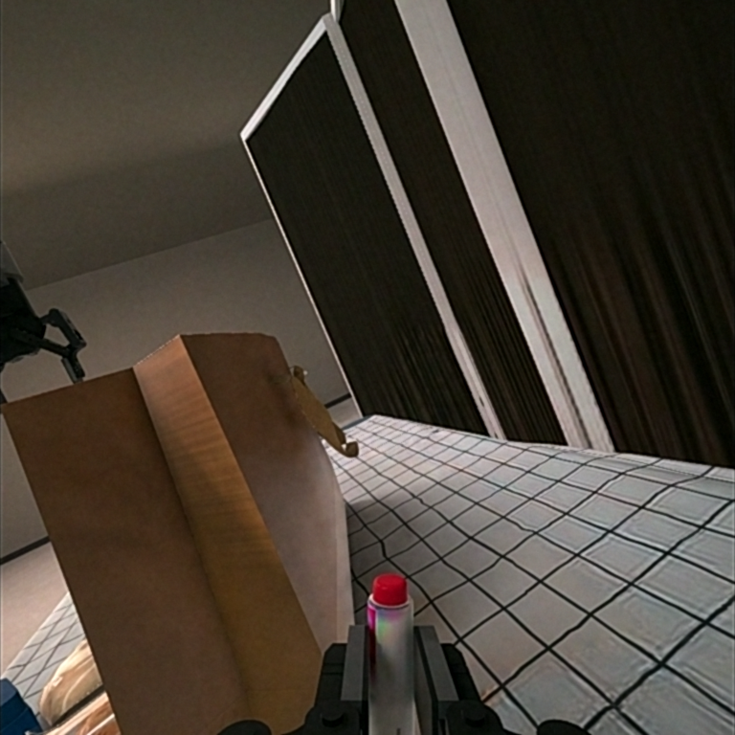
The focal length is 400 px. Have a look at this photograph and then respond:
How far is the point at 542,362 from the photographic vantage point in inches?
29.90

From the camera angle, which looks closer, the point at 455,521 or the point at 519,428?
the point at 455,521

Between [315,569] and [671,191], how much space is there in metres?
0.603

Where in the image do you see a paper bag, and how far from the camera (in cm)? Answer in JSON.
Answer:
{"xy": [189, 605], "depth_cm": 23.0}

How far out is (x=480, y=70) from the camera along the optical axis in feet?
2.230

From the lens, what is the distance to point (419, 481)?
0.582 metres

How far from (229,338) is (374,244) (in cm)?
105.8

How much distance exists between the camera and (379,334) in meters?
1.376

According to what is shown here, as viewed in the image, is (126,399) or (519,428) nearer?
(126,399)

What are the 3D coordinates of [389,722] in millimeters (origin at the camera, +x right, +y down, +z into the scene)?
(7, 107, 122)

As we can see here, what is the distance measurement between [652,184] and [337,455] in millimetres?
715

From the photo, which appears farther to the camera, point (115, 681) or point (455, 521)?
point (455, 521)

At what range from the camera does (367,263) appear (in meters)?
1.289

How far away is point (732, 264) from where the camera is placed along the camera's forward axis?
0.486 metres

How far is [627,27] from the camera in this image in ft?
1.583

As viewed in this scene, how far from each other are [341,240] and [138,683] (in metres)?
1.271

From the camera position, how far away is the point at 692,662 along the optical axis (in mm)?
218

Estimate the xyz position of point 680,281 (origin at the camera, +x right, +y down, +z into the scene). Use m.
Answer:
(0.426, -0.117, 0.549)
